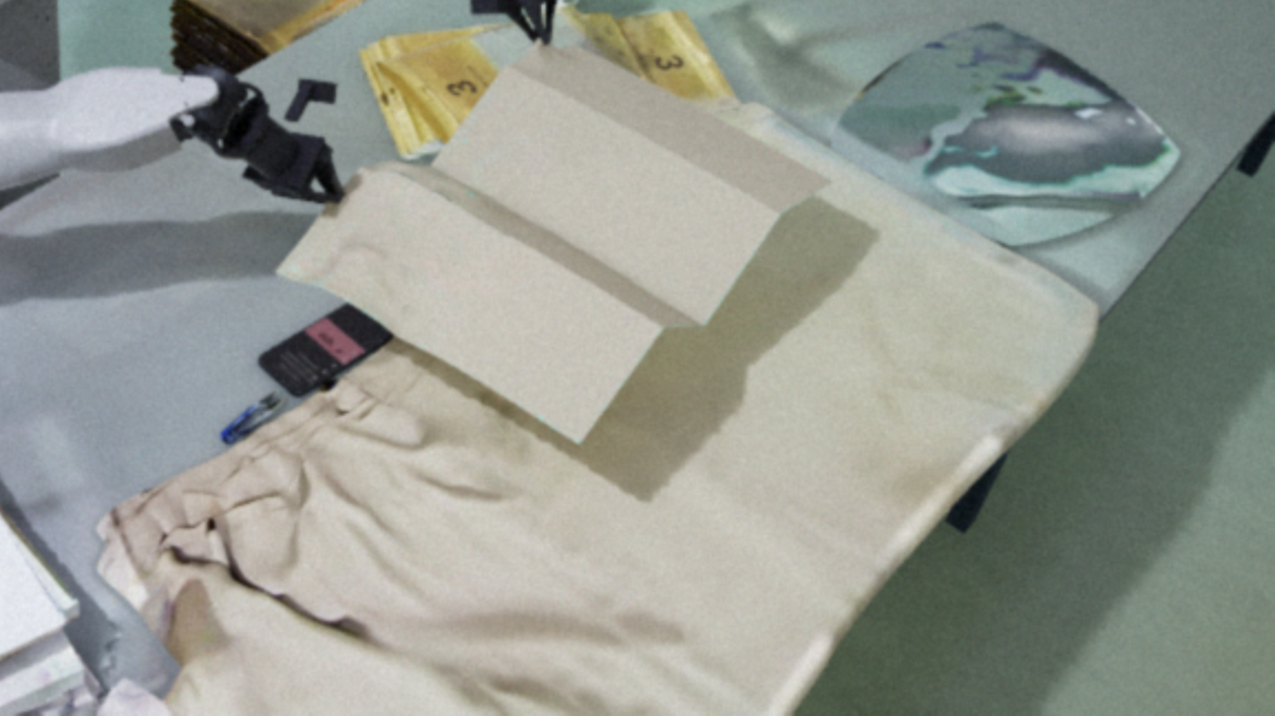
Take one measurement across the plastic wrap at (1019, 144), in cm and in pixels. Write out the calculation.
True span ≈ 42.8 cm
Opposite edges: (888, 68), (1128, 207)
Apparent span = sqrt((1128 - 888)^2 + (207 - 68)^2) = 277 px
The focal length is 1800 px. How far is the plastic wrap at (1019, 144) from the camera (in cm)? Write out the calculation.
Distance from the camera = focal length * true span / apparent span = 1800 * 42.8 / 277 = 278.1 cm
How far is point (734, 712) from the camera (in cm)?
192.8
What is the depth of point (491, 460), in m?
2.12
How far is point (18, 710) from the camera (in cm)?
176.7
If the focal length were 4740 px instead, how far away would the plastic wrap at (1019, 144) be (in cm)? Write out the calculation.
Distance from the camera = focal length * true span / apparent span = 4740 * 42.8 / 277 = 732.4 cm
